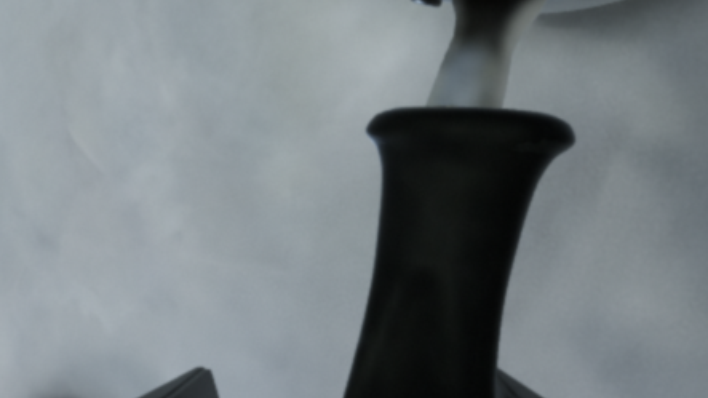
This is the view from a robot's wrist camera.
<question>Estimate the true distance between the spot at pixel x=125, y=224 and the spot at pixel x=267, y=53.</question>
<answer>111 mm</answer>
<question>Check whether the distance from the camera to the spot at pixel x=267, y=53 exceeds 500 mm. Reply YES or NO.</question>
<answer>NO</answer>
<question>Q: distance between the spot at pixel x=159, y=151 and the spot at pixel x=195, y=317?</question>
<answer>About 74 mm.</answer>
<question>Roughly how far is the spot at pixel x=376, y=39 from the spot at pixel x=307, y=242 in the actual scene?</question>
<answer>It comes to 79 mm.</answer>
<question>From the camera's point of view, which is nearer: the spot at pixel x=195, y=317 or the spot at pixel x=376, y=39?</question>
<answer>The spot at pixel x=376, y=39 sits closer.</answer>
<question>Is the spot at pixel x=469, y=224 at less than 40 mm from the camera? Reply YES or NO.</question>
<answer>NO</answer>
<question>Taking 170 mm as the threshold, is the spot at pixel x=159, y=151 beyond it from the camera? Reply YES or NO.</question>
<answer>YES</answer>
